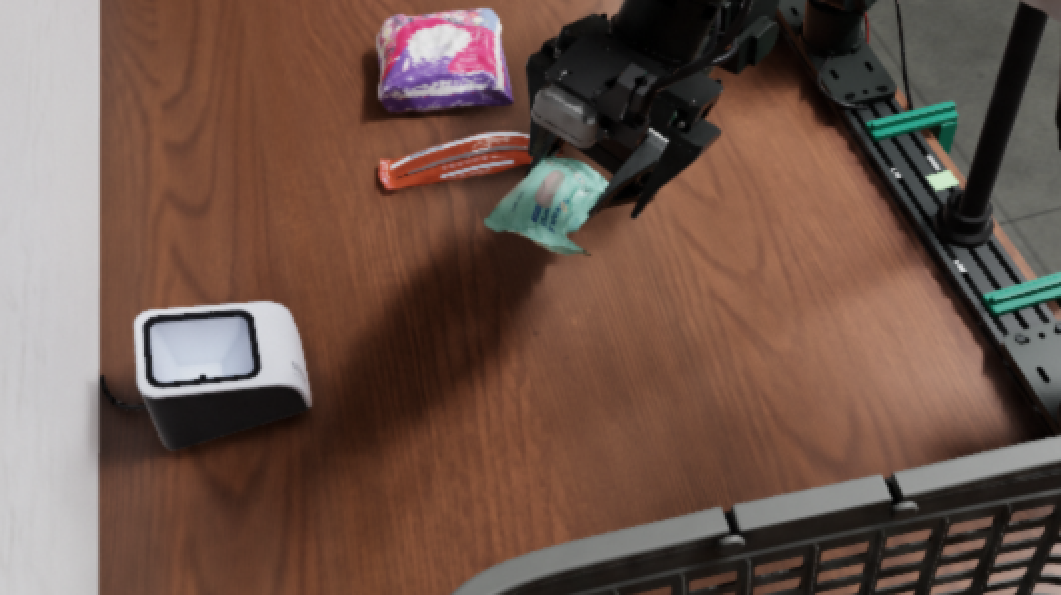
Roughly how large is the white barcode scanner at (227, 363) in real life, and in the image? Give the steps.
Physical size ≈ 13.8 cm
Edge pixels: (137, 386), (301, 346)
Apparent size = √((301 − 137)² + (386 − 346)²) = 169 px
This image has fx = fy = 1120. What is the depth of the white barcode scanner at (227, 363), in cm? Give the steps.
Depth = focal length × physical size ÷ apparent size = 1120 × 13.8 ÷ 169 = 91.5 cm
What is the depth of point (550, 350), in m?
1.00
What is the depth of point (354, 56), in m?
1.28
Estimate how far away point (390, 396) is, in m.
0.97
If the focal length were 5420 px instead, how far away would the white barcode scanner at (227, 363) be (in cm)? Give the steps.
Depth = focal length × physical size ÷ apparent size = 5420 × 13.8 ÷ 169 = 442.6 cm
